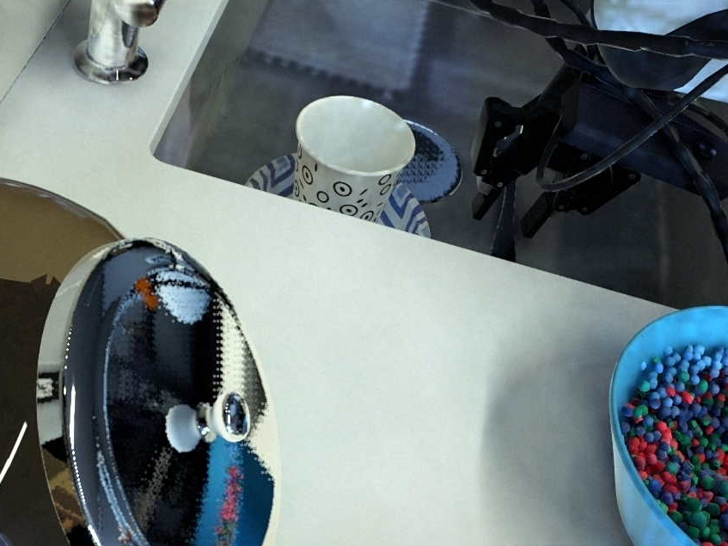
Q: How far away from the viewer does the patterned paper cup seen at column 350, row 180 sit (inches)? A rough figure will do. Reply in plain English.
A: The image puts the patterned paper cup seen at column 350, row 180 at a depth of 32 inches.
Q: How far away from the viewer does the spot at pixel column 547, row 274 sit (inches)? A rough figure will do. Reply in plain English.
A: The image puts the spot at pixel column 547, row 274 at a depth of 27 inches.
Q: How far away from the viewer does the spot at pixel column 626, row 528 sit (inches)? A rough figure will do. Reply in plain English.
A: The image puts the spot at pixel column 626, row 528 at a depth of 22 inches.
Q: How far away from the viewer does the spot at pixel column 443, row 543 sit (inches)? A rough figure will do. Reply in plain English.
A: The image puts the spot at pixel column 443, row 543 at a depth of 21 inches.
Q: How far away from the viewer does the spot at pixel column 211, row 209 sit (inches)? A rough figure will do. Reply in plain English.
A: The image puts the spot at pixel column 211, row 209 at a depth of 26 inches.
